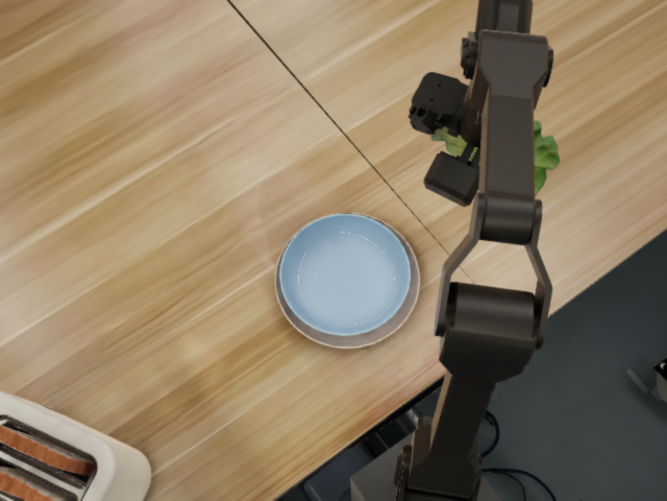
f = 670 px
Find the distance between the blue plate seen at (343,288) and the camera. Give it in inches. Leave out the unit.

40.0

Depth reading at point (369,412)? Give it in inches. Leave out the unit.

37.5

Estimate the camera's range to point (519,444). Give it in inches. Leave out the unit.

65.0

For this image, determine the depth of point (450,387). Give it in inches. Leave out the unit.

23.2

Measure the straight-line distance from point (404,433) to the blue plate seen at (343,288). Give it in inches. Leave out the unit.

28.1

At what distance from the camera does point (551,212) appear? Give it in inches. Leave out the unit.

42.1

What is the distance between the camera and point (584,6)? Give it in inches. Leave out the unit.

48.5

